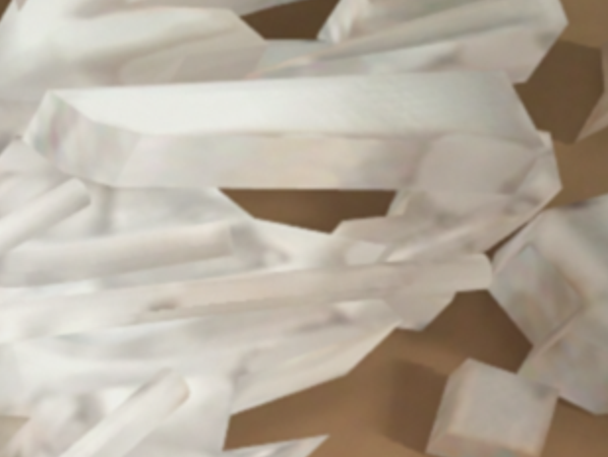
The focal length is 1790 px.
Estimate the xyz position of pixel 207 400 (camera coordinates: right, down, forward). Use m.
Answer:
(-0.011, 0.020, 0.206)

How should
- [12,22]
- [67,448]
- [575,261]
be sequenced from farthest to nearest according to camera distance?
[12,22], [575,261], [67,448]

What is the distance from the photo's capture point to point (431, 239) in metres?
0.235

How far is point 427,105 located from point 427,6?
3.0 centimetres

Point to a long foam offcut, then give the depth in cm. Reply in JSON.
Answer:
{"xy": [359, 150], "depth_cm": 22.7}

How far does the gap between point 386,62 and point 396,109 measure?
0.059ft

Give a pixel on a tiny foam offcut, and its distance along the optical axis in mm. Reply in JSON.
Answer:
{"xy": [481, 408], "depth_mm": 215}

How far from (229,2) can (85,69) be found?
0.033 m

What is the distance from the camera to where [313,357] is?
0.214m

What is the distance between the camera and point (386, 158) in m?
0.229

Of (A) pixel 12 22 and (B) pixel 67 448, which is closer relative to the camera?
(B) pixel 67 448

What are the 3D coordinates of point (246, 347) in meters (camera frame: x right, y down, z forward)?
(-0.007, 0.014, 0.212)

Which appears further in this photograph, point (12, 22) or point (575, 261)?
point (12, 22)

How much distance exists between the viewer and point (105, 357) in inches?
8.26

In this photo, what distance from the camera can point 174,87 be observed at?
0.235m

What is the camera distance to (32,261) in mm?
212

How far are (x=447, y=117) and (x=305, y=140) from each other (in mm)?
22

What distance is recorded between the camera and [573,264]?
0.737ft

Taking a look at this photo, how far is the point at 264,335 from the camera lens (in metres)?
0.213
